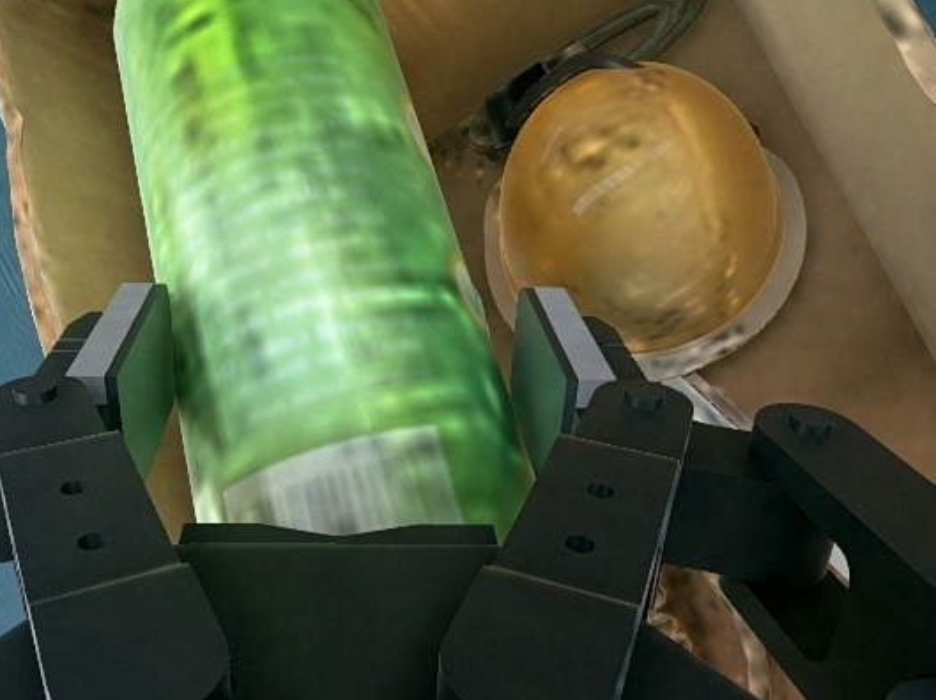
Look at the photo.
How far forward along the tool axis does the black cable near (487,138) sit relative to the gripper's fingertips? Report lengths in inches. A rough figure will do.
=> ~6 inches
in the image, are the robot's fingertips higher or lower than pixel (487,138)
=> lower
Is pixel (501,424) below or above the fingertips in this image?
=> below
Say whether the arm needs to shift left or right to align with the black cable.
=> right
